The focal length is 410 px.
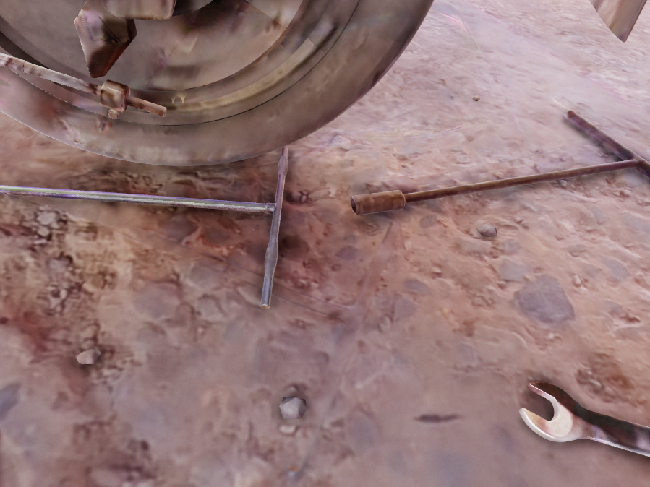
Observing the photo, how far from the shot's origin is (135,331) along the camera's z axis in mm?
240

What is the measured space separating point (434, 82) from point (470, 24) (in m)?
0.193

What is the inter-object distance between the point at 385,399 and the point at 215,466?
9.3cm

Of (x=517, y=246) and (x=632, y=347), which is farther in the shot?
(x=517, y=246)

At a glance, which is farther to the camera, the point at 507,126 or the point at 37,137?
the point at 507,126

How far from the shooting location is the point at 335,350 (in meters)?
0.243

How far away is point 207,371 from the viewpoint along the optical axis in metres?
0.226

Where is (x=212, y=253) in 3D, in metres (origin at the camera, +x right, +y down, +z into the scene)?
(-0.079, 0.007, 0.287)

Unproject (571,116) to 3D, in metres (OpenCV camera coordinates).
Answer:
(0.255, -0.131, 0.437)

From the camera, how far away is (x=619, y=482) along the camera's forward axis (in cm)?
21.0

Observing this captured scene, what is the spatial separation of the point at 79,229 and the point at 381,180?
235 mm

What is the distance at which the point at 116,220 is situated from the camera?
295 mm

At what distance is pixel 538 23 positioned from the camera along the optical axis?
64.0 centimetres

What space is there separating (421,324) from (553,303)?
0.092 metres

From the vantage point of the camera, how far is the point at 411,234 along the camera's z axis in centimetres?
31.5

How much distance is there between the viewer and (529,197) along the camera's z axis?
1.161 ft

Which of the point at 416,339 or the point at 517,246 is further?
the point at 517,246
